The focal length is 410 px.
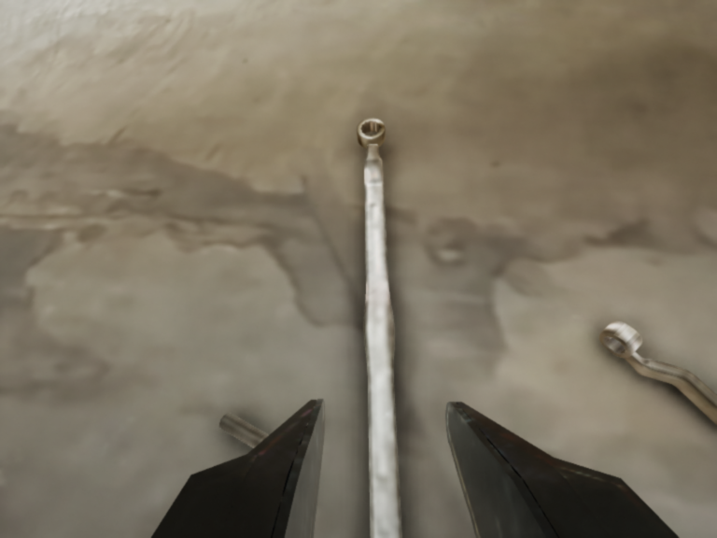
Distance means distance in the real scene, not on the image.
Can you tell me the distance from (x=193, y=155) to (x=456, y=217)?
0.133 metres

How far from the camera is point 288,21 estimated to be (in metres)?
0.247

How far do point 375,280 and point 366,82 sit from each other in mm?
123

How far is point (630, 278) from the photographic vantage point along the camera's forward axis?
153 mm

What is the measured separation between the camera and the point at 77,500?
5.19 inches

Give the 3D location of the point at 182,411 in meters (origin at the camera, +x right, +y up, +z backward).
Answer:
(-0.062, -0.050, -0.143)

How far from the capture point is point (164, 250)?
177 millimetres

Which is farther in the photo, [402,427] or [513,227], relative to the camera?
[513,227]

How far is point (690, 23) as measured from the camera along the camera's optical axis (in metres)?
0.214

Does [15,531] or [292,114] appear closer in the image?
[15,531]

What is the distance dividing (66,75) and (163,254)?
0.507 feet

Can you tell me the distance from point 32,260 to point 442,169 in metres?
0.188

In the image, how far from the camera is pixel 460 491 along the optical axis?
0.410 ft

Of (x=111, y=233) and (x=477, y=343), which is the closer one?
(x=477, y=343)

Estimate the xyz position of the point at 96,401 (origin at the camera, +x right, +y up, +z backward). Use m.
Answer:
(-0.095, -0.048, -0.147)

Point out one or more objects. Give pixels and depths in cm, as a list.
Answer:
- silver ring wrench (380, 344): 13.8 cm
- small metal bolt (231, 424): 13.3 cm
- silver double ring spanner (625, 335): 13.1 cm

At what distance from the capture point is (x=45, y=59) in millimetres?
250

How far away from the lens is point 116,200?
0.635 feet
